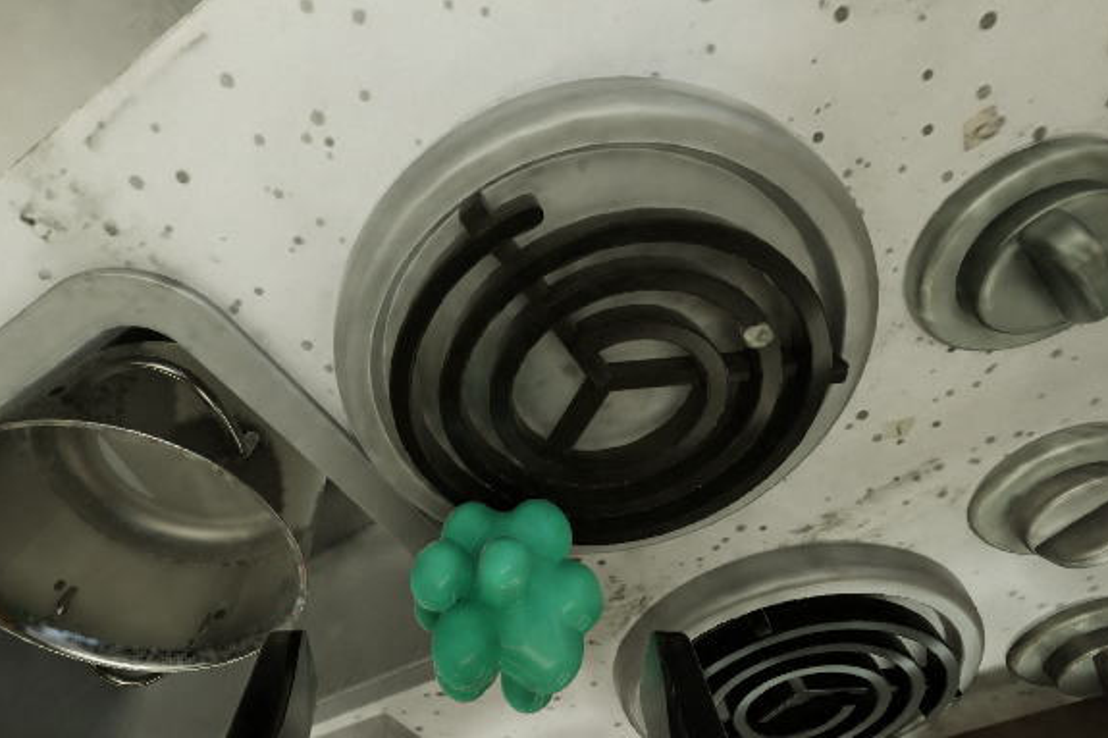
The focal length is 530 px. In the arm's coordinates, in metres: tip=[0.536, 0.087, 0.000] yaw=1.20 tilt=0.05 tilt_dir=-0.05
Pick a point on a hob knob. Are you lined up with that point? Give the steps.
Hob knob: pixel (1083, 663)
Spot straight below the gripper: (479, 513)
Error right in the picture ≈ 0.219 m
Error up in the picture ≈ -0.095 m
Picture right, in the arm's axes = (cos(yaw), sin(yaw)) = (cos(1.20), sin(1.20)) = (0.362, 0.932)
Picture up, in the arm's axes = (-sin(yaw), cos(yaw)) = (-0.932, 0.362)
Move = error right * picture right + error up * picture up = 0.219 * (0.362, 0.932) + (-0.095) * (-0.932, 0.362) = (0.168, 0.170) m
New position = tip + move = (0.536, 0.087) + (0.168, 0.170) = (0.704, 0.257) m
Length of the move = sqrt(0.168^2 + 0.170^2) = 0.239 m
Lined up (within 0.02 m)? 0.239 >= 0.02, so no
